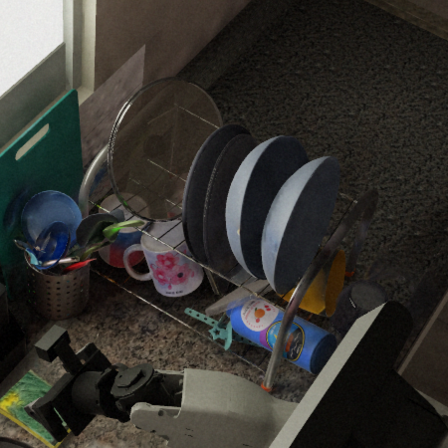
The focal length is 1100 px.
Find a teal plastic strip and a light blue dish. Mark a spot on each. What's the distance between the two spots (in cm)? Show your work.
Teal plastic strip: at (227, 337), depth: about 169.3 cm
Light blue dish: at (309, 192), depth: about 163.5 cm
Offset in the image plane: about 25.3 cm
Depth offset = 169.3 - 163.5 = 5.8 cm
Distance = sqrt(offset in the image plane^2 + depth offset^2) = sqrt(25.3^2 + 5.8^2) = 26.0 cm
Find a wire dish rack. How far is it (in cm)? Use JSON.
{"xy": [285, 327], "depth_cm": 155.1}
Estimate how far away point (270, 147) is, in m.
1.60
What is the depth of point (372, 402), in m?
0.83
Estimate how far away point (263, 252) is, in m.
1.52
